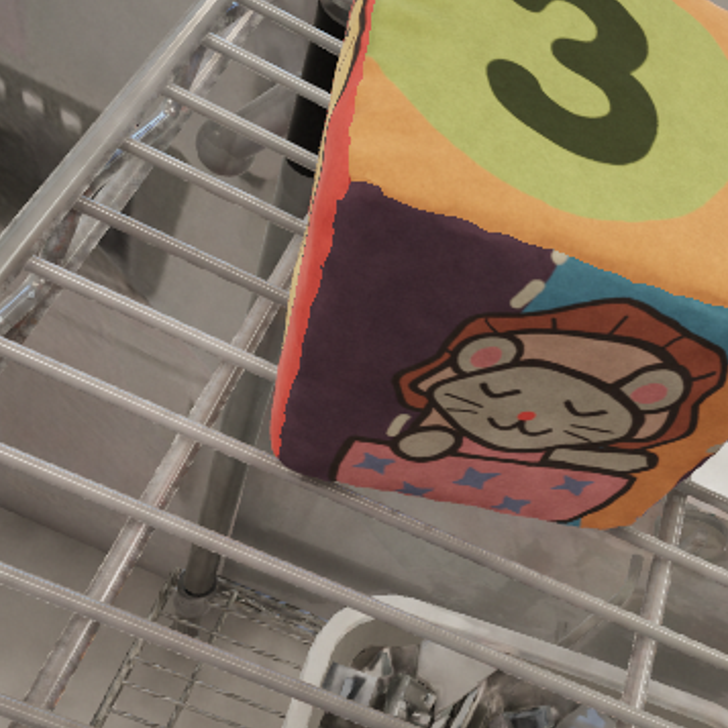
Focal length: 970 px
Does the surface at (52, 547) sit beyond the 200 centimetres mark from the camera? Yes or no? Answer: no
Between the surface at (537, 533) and the colourful cloth cube near (482, 219), what's the distance? (in cm) No need to be exact. Answer: about 56 centimetres
depth check: the surface at (213, 594) beyond the colourful cloth cube near (482, 219)? Yes or no? Answer: yes
Measure the straight-line distance from the surface at (257, 394) to the surface at (52, 547). (in cm) No need to be exact. Answer: about 48 centimetres
farther from camera: the surface at (1, 5) than the surface at (537, 533)? Yes or no? Answer: no
